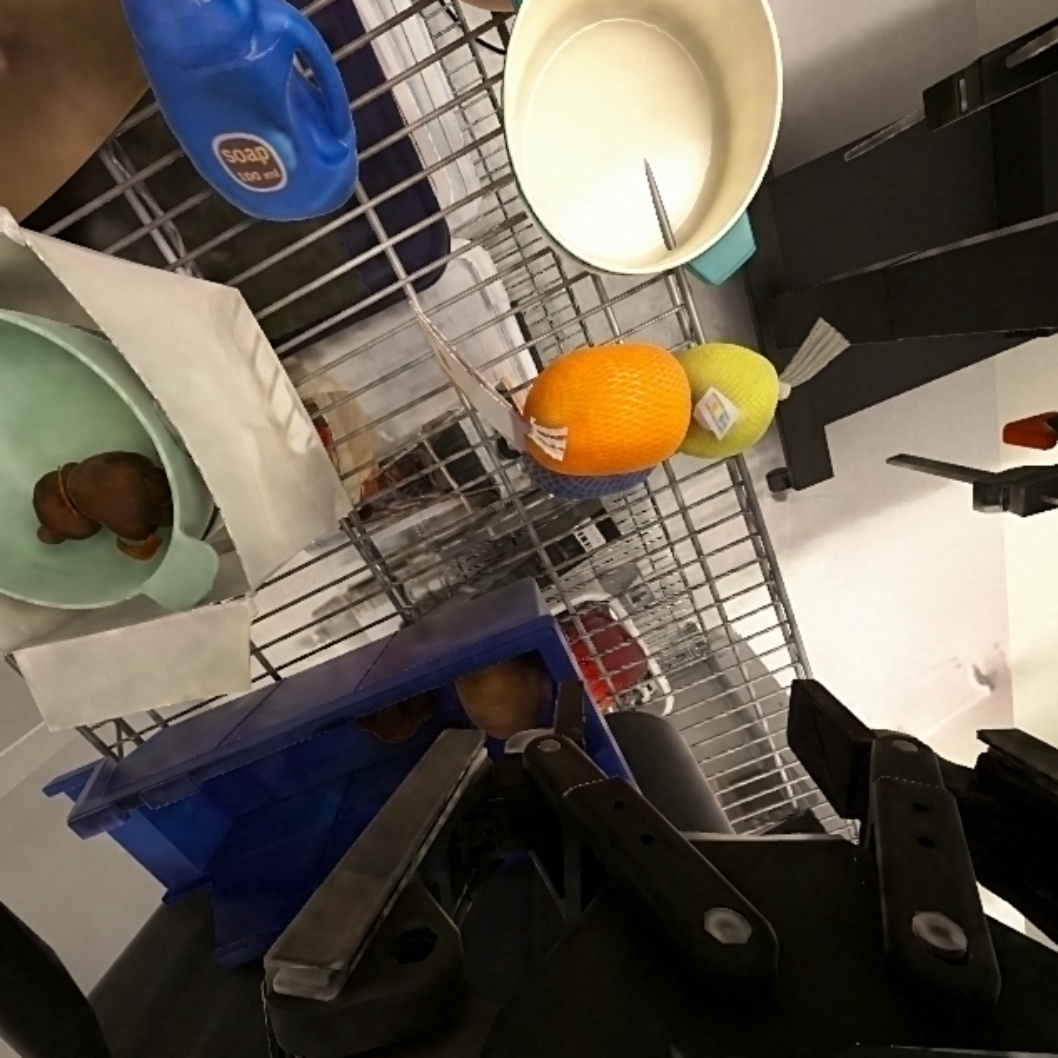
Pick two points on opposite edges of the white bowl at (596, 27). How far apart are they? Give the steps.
Real size: about 12.5 cm
Edge pixels: (502, 120), (779, 120)
Size in pixels = 779 - 502 = 277 px
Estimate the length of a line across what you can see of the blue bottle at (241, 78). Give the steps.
Real size: about 7.4 cm
Edge pixels: (162, 113), (325, 43)
Size in pixels = sqrt((325 - 162)^2 + (113 - 43)^2) = 177 px
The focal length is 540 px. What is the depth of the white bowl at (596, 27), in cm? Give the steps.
Depth = focal length * real size / size in pixels = 540 * 12.5 / 277 = 24.4 cm
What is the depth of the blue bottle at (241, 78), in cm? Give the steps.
Depth = focal length * real size / size in pixels = 540 * 7.4 / 177 = 22.6 cm
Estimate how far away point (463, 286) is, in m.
0.67
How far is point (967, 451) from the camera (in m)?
1.11
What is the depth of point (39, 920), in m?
0.79
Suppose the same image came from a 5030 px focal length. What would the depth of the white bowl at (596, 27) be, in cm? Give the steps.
Depth = focal length * real size / size in pixels = 5030 * 12.5 / 277 = 227.0 cm
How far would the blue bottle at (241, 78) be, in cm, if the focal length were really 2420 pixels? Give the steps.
Depth = focal length * real size / size in pixels = 2420 * 7.4 / 177 = 101.2 cm
